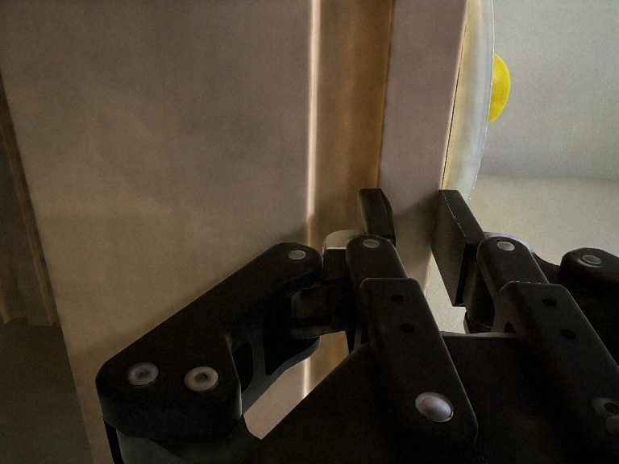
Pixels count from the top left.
**Question:** How far are pixel (405, 440) and pixel (567, 164) from each other?
A. 191.9 cm
B. 125.2 cm
**Answer:** B.

**Question:** For the log: distance between pixel (7, 245) and pixel (584, 1)?
A. 109.7 cm
B. 160.6 cm
**Answer:** A.

**Question:** As seen in the photo, which lies farther from the camera: pixel (584, 1) or pixel (285, 15)?
A. pixel (285, 15)
B. pixel (584, 1)
**Answer:** B.

**Question:** Distance of pixel (7, 245) from the lens?
A. 80.7 cm
B. 43.4 cm
C. 23.3 cm
D. 150.0 cm
**Answer:** B.

**Question:** Looking at this photo, what's the depth of pixel (255, 162)?
A. 77.4 cm
B. 35.5 cm
C. 168.8 cm
D. 16.3 cm
**Answer:** D.

**Question:** Could you estimate how far pixel (405, 440) is from the camera?
A. 11.9 cm
B. 7.0 cm
**Answer:** B.

**Question:** How far does pixel (255, 162) sit from pixel (9, 345)?
A. 124.0 cm
B. 26.0 cm
C. 56.8 cm
**Answer:** C.

**Question:** Now determine: pixel (9, 345) or pixel (567, 164), which is farther from the camera?
A. pixel (567, 164)
B. pixel (9, 345)
**Answer:** A.

